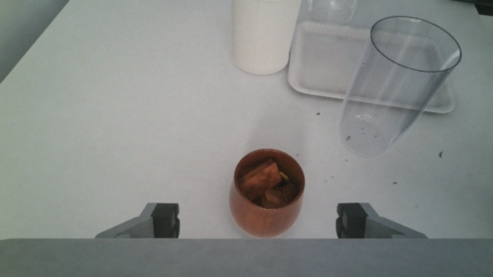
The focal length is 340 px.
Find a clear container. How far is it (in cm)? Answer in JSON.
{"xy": [388, 91], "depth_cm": 33.0}
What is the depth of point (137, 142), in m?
0.426
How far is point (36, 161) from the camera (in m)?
0.402
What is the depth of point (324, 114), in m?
0.471
